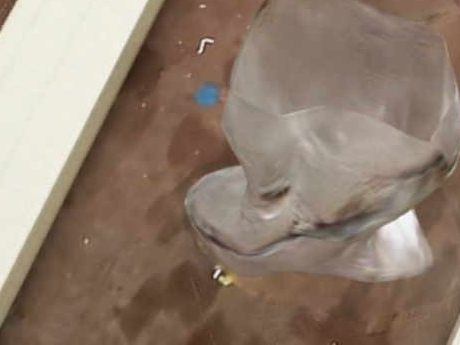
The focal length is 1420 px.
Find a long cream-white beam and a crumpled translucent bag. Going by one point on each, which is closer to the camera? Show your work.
Long cream-white beam: at (91, 52), depth ≈ 74.5 cm
Crumpled translucent bag: at (378, 127), depth ≈ 64.6 cm
Comparison: 64.6 < 74.5
Closer: crumpled translucent bag
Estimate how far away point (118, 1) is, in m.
0.756
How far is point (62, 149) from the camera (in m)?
0.725
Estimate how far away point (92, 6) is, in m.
0.756
